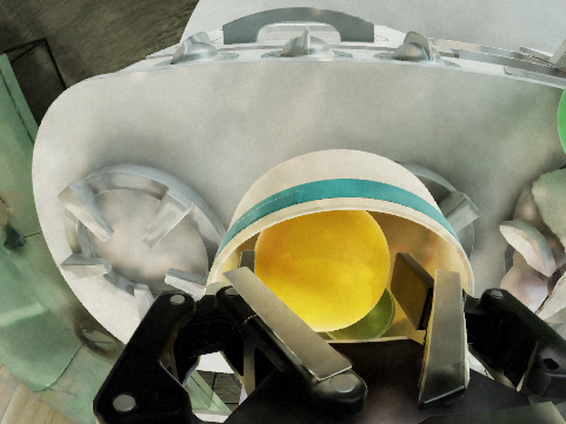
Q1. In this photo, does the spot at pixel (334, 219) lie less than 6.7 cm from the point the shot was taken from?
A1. nope

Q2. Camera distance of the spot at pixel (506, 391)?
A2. Depth: 7.3 cm.

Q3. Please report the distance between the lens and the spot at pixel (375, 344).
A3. Approximately 9.7 cm.

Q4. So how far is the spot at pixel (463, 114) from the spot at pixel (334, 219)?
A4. I'd say 10.7 cm.

